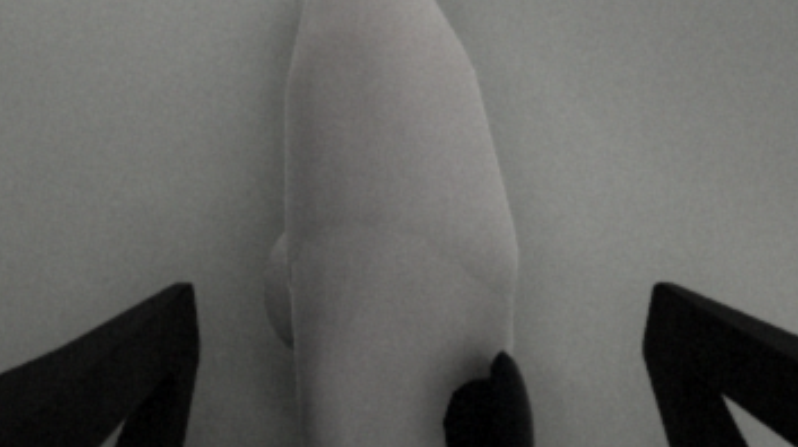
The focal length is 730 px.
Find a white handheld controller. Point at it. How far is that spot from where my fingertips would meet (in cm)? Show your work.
Where the fingertips would meet: pixel (422, 315), depth ≈ 12.0 cm
White handheld controller: pixel (410, 380), depth ≈ 9.3 cm
Ahead = object depth − fingertip depth = 9.3 − 12.0 = -2.7 cm
Right of the fingertips ≈ -0.3 cm
Down from the fingertips ≈ 0.2 cm
Distance = √(ahead² + right² + down²) = √((-2.7)² + (-0.3)² + 0.2²) = 2.7 cm
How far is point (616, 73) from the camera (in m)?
0.17
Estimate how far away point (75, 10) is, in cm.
17.6
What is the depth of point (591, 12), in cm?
17.7
